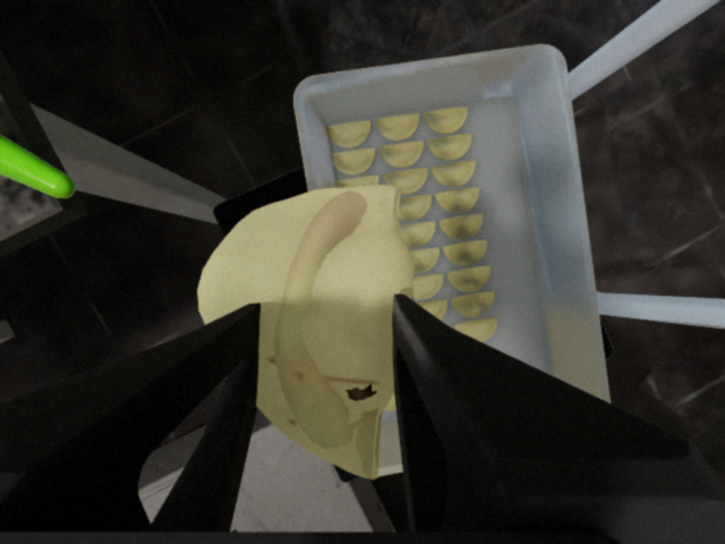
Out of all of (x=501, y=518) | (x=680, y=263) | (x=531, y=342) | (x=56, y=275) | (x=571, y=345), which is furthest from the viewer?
(x=680, y=263)

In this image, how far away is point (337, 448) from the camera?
0.357 ft

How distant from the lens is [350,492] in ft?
2.13

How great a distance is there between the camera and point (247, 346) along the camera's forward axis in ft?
0.31

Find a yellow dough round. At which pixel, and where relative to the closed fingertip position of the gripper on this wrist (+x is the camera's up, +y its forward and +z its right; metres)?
[318,241], offset (0.021, -0.001, -0.003)

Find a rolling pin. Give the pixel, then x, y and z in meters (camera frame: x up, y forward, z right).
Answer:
(18, 168), at (0.037, 0.147, -0.122)

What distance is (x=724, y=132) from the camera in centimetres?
92.2

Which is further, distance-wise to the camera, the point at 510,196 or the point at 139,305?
the point at 139,305

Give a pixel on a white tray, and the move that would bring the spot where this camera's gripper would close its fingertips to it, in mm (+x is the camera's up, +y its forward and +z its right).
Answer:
(540, 329), offset (-53, 365, 216)

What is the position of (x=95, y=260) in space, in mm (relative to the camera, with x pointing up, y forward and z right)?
(25, 854, -552)

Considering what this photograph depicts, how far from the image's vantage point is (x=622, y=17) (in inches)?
35.30

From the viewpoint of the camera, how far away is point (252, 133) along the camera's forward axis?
0.86 meters

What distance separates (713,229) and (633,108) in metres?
0.33

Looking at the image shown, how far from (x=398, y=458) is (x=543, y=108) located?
0.39m

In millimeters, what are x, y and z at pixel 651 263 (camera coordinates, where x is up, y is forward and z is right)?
(19, 926, 649)

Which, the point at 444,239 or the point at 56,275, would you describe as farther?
the point at 56,275

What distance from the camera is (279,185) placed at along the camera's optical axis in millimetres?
454

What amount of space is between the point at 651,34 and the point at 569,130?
0.09 meters

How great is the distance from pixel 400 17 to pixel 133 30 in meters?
0.55

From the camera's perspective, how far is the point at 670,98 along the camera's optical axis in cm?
91.1

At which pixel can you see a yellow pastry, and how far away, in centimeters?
(472, 281), 45.6 centimeters
